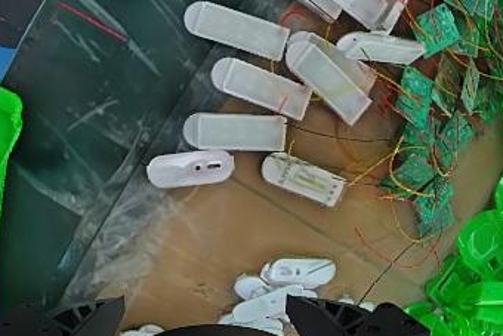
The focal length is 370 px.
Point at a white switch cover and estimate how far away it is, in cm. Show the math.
Pixel: (159, 175)
Opposite edges: (148, 173), (233, 163)
Span in pixels = √((233 − 148)² + (173 − 163)²) = 86 px
Physical span ≈ 5.0 cm
Depth = focal length × physical span / span in pixels = 370 × 5.0 / 86 = 21.5 cm
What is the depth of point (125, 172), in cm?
21.6
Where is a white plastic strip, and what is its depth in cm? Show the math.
Pixel: (206, 21)
Opposite edges: (200, 1), (286, 42)
Span in pixels = √((286 − 200)² + (42 − 1)²) = 95 px
Physical span ≈ 5.3 cm
Depth = focal length × physical span / span in pixels = 370 × 5.3 / 95 = 20.6 cm
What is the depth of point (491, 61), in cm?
19.1
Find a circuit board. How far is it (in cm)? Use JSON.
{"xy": [438, 191], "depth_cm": 22.8}
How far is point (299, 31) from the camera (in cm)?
20.2
